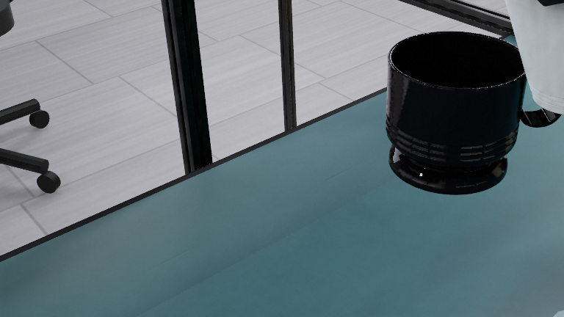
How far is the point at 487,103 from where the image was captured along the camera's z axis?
370 millimetres

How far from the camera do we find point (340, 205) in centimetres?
60.2

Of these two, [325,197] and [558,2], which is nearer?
[558,2]

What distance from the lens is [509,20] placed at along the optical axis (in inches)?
34.00

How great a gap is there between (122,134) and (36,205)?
378 mm

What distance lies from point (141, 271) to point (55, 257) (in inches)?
2.82

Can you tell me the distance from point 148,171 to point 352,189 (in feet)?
4.759

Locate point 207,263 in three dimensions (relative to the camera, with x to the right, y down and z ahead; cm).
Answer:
(-5.5, 7.8, 54.8)

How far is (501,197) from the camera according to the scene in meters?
0.599

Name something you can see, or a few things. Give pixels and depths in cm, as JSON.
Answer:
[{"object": "black container", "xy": [465, 141], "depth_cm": 38.1}]

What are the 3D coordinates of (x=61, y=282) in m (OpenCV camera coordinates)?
(-0.160, 0.090, 0.538)

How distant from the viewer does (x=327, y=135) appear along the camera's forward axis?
2.281ft

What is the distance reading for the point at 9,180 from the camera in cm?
200.0

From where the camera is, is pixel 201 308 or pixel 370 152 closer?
pixel 201 308

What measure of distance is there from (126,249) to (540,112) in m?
0.317

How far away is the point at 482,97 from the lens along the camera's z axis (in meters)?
0.368

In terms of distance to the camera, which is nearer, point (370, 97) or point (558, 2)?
point (558, 2)

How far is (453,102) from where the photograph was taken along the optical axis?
37.0cm
